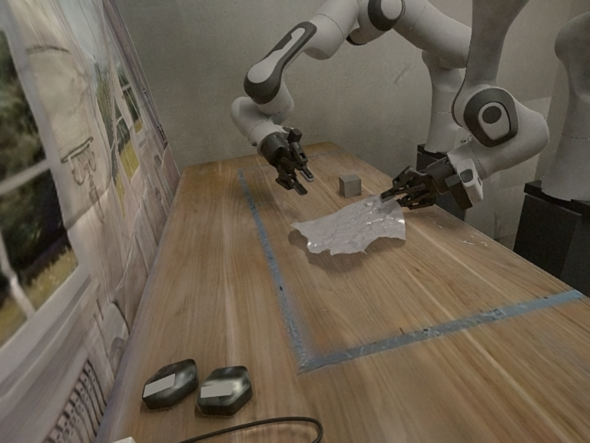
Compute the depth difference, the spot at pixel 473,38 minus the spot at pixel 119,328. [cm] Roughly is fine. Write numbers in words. Fourteen centimetres
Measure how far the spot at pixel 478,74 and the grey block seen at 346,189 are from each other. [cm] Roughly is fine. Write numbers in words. Forty-two centimetres
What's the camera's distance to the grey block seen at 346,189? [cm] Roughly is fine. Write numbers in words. Ninety-five centimetres
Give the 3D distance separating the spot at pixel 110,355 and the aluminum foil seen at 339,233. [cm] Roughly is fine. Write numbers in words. Fifty centimetres
